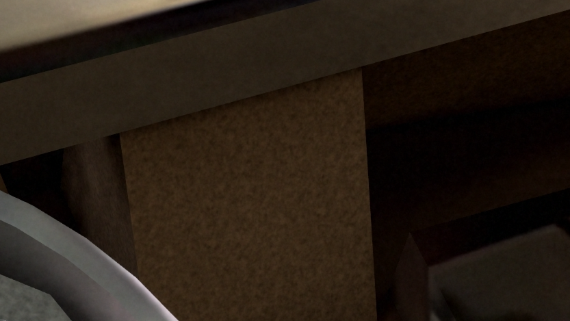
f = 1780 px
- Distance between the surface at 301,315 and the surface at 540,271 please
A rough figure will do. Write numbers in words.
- Five inches
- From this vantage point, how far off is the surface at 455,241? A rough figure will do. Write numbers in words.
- Thirty-eight inches
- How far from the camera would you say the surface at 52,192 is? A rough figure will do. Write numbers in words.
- Forty inches
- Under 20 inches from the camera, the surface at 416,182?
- No
